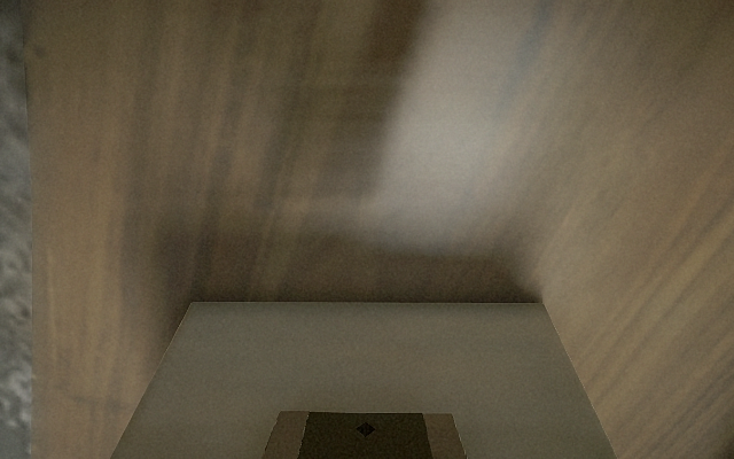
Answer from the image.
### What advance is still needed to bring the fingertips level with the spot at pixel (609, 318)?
For the fingertips to be even with the spot at pixel (609, 318), the arm must advance 7.0 cm.

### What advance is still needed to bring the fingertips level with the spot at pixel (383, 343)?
For the fingertips to be even with the spot at pixel (383, 343), the arm must advance 5.0 cm.

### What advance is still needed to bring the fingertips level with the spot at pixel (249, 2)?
For the fingertips to be even with the spot at pixel (249, 2), the arm must advance 3.6 cm.

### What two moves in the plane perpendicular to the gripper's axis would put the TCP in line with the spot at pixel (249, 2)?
The in-plane displacement from the gripper axis to the spot at pixel (249, 2) amounts to 2.7 cm left and 8.7 cm up.

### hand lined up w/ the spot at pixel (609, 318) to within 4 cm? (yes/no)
no

